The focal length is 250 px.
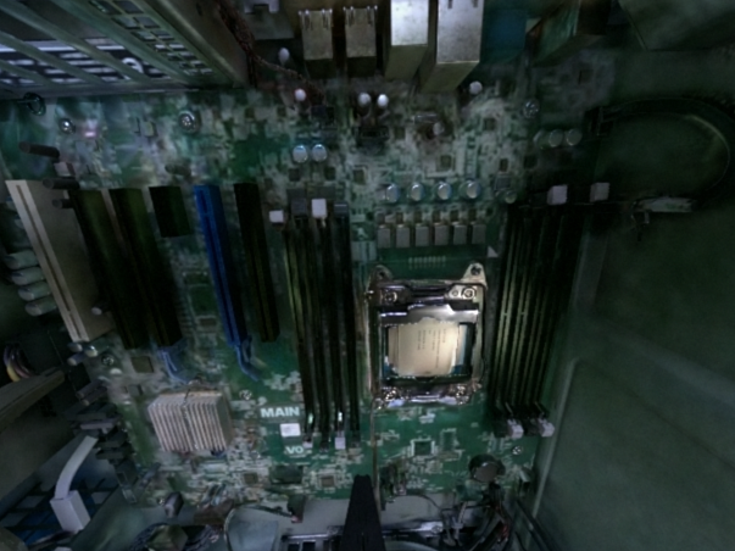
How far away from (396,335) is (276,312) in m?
0.075

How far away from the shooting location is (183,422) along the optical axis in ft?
0.535

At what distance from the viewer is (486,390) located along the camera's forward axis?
17.7 centimetres

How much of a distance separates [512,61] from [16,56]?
0.766 feet

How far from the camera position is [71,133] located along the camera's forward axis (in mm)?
120

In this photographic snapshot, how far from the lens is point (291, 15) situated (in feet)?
0.330

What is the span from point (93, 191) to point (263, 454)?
0.198 meters

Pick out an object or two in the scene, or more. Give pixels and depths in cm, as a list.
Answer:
- silver cpu [413, 359]: 15.9 cm

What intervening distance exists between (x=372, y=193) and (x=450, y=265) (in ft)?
0.203

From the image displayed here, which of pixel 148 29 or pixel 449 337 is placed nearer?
pixel 148 29

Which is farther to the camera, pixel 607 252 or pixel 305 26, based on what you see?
pixel 607 252

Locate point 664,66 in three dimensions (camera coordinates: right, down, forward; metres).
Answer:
(0.125, -0.088, 0.109)

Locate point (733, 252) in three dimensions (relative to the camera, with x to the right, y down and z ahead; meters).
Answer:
(0.133, -0.008, 0.094)

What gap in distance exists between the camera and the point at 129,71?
0.337ft

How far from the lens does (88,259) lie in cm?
13.9

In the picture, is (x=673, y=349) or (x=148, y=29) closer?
(x=148, y=29)

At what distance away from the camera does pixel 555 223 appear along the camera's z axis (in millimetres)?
141

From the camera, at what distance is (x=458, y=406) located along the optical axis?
18.2 centimetres
